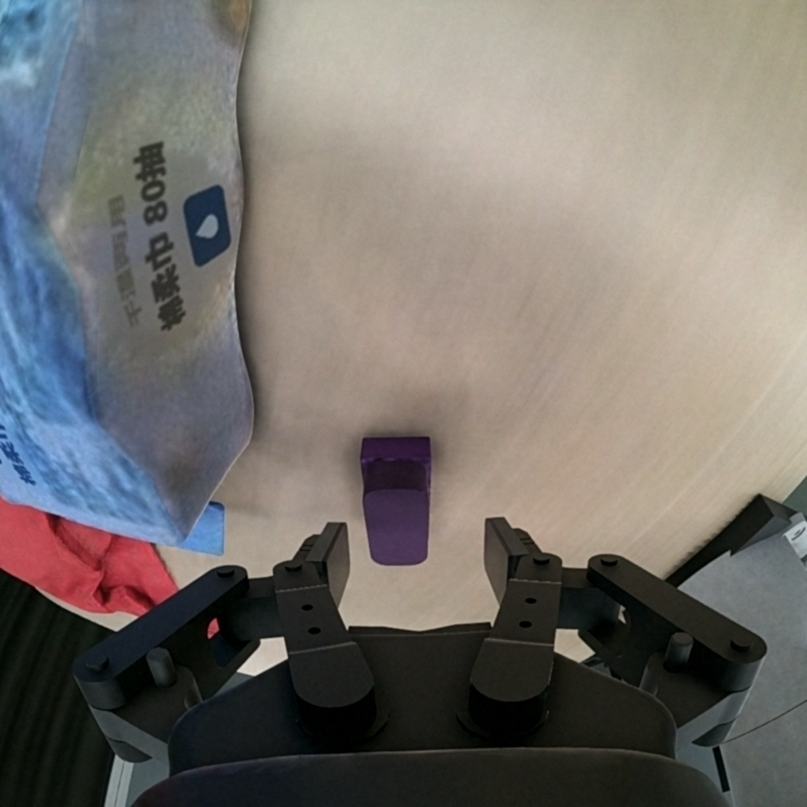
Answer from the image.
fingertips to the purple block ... 37mm
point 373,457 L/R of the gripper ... left
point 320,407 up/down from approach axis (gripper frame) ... up by 49mm
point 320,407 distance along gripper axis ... 40mm
